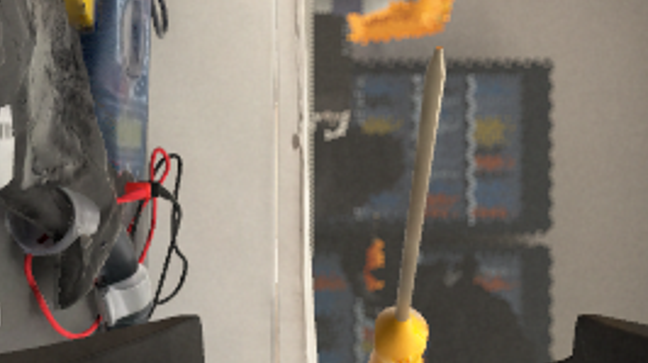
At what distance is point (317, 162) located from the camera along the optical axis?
0.76m

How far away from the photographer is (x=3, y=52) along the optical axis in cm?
35.1

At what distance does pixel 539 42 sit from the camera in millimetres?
753

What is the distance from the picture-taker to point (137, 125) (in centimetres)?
50.9

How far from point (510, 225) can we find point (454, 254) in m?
0.05

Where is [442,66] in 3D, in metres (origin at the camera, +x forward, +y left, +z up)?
(0.156, -0.021, 0.020)

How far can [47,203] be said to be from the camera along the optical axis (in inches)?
15.76

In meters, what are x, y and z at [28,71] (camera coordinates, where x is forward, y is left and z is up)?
(0.383, 0.123, 0.046)

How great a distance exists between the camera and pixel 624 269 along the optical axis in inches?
29.13

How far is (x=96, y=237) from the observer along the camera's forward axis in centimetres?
44.2

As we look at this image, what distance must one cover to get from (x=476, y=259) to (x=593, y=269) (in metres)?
0.10

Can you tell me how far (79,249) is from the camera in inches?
16.50

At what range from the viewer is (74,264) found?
1.375ft

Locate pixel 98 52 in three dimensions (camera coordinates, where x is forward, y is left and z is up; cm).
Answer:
(46.5, 11.4, 6.6)
